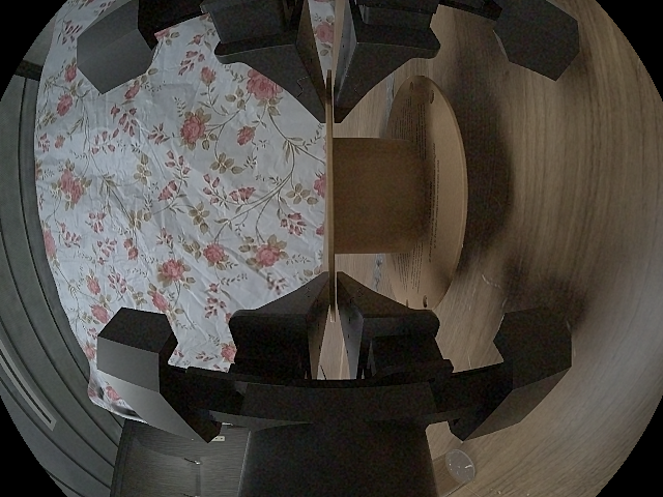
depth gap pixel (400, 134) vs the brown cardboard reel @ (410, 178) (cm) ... 4.5
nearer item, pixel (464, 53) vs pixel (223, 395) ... pixel (223, 395)
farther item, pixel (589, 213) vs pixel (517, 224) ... pixel (517, 224)
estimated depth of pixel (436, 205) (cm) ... 13.5
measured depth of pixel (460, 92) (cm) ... 16.1
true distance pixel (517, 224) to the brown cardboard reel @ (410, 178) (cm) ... 8.0
